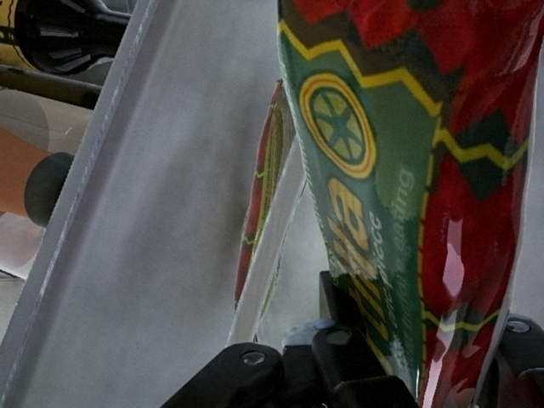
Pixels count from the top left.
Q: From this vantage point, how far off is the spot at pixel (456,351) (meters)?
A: 0.104
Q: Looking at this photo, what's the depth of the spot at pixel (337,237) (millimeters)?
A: 128
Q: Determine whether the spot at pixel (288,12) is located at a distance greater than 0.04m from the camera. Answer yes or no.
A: Yes
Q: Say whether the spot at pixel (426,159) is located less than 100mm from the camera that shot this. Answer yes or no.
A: Yes
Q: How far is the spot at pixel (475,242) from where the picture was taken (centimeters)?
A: 8.3
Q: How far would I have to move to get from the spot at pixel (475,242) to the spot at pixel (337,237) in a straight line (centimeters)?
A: 4.8
